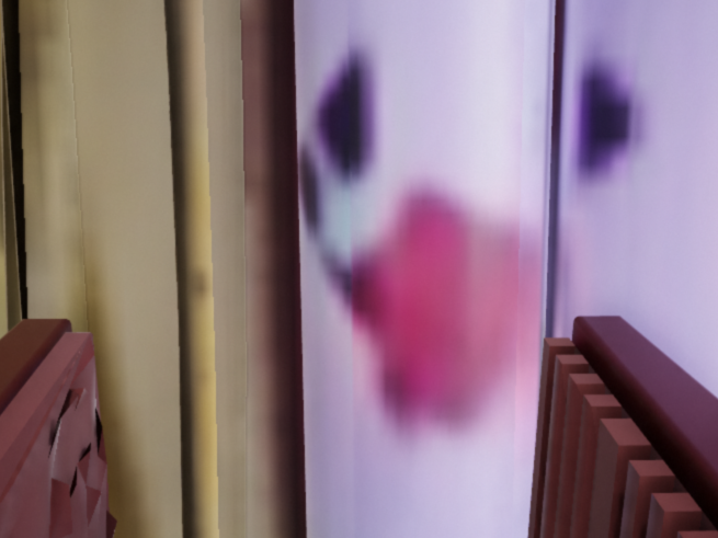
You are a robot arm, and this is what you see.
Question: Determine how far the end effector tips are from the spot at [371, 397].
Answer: The spot at [371, 397] is 2.0 cm away.

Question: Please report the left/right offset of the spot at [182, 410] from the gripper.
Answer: 1.8 cm left, roughly.

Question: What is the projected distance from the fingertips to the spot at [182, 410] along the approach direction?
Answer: The spot at [182, 410] is 3.9 cm ahead.

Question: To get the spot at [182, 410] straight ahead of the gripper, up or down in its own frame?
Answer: Move the gripper down.

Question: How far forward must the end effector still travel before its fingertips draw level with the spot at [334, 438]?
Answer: Close to 2.1 cm.

